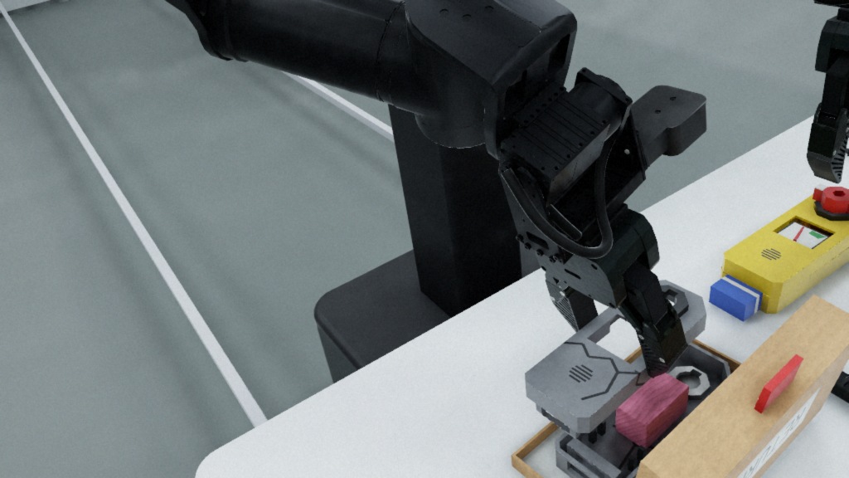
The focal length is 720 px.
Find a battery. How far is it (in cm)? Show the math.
Position in the image: (750, 299)
Edge pixels: (713, 284), (758, 310)
Size in the image = √((758 − 713)² + (310 − 284)²) = 52 px
Physical size ≈ 5.3 cm
Distance from the camera = focal length × physical size ÷ size in the image = 720 × 5.3 ÷ 52 = 73.4 cm
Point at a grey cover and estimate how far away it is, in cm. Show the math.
Position in the image: (558, 380)
Edge pixels: (563, 342), (616, 408)
Size in the image = √((616 − 563)² + (408 − 342)²) = 85 px
Physical size ≈ 7.7 cm
Distance from the camera = focal length × physical size ÷ size in the image = 720 × 7.7 ÷ 85 = 65.2 cm
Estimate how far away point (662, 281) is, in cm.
70.4
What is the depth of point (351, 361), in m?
1.399
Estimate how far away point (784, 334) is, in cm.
57.1
